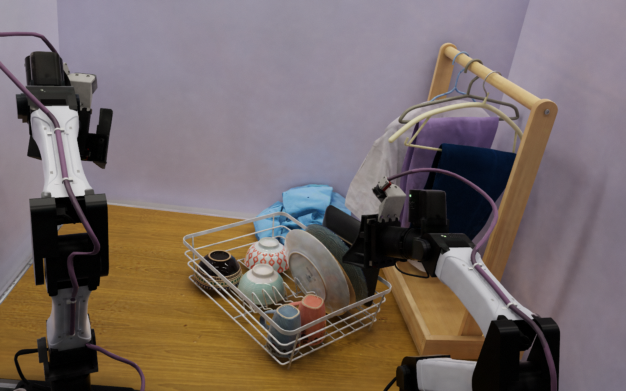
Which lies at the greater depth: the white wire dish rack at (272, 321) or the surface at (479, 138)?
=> The surface at (479, 138).
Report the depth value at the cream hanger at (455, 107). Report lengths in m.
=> 1.2 metres.
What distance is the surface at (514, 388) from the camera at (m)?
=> 0.7 metres.
